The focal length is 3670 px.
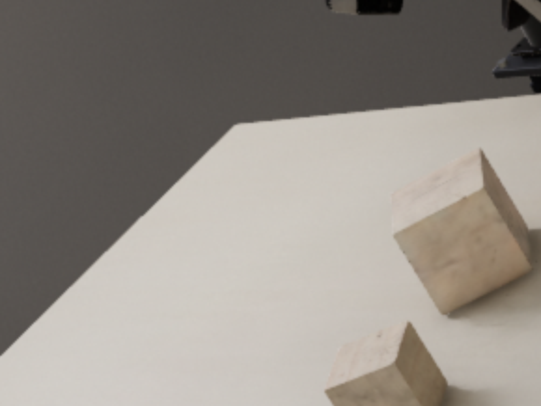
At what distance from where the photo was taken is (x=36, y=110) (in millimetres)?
4055

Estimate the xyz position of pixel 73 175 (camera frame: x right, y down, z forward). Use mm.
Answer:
(-218, -30, 4082)

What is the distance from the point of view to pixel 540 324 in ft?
8.885

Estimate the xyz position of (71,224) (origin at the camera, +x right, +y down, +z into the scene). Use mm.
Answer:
(-220, 24, 4077)

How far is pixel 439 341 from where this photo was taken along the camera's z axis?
9.105ft

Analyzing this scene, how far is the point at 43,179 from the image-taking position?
405.7 cm

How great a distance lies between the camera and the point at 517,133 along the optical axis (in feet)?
9.949

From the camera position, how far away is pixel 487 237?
9.120ft

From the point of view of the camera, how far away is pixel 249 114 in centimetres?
424.1

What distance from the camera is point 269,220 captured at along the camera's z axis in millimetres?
3158

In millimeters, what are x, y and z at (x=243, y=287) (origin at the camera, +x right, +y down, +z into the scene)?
(-23, 71, 3064)

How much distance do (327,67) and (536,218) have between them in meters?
1.464

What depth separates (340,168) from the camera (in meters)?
3.172
